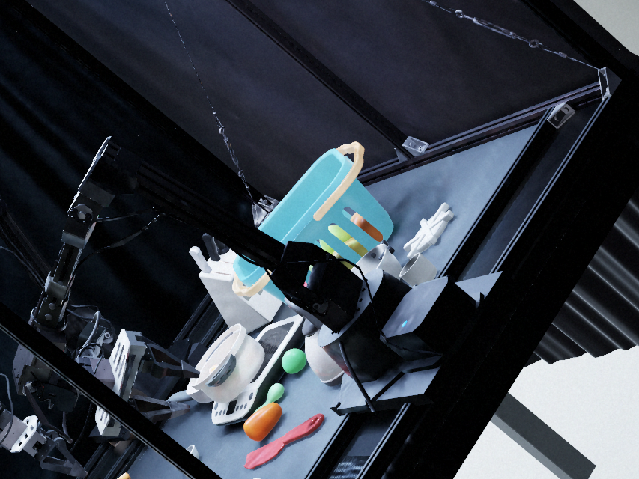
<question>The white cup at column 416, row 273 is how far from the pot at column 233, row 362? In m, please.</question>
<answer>0.36</answer>
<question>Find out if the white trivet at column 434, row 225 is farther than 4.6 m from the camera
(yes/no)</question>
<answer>no</answer>
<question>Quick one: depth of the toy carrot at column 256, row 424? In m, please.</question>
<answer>2.89</answer>
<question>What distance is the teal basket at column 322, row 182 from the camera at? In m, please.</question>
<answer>3.17</answer>
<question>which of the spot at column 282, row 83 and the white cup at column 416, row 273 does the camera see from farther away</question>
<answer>spot at column 282, row 83</answer>
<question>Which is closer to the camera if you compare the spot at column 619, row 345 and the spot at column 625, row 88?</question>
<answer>spot at column 625, row 88</answer>
